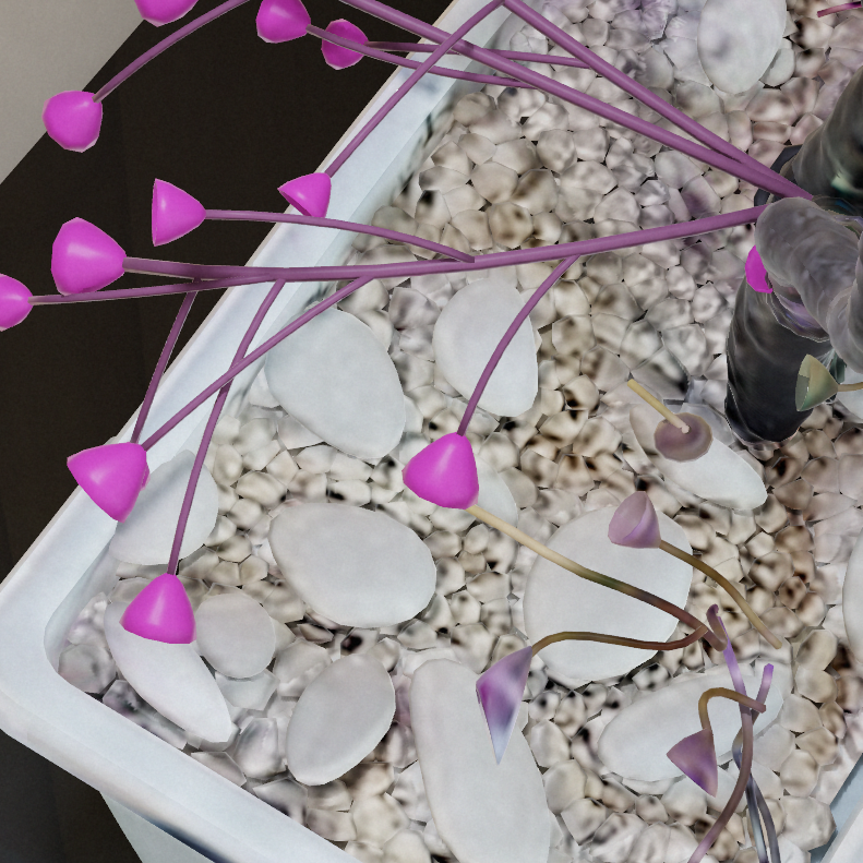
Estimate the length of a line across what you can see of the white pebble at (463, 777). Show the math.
Real size ≈ 1.8 cm
Edges: (424, 786), (535, 762)
Size in the image = √((535 - 424)² + (786 - 762)²) = 114 px
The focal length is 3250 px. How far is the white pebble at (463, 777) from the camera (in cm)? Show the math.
Distance = focal length × real size / size in the image = 3250 × 1.8 / 114 = 51.3 cm
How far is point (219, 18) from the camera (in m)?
0.73
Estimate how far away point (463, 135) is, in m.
0.57
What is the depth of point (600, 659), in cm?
51.5
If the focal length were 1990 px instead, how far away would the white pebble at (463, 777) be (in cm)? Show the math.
Distance = focal length × real size / size in the image = 1990 × 1.8 / 114 = 31.4 cm
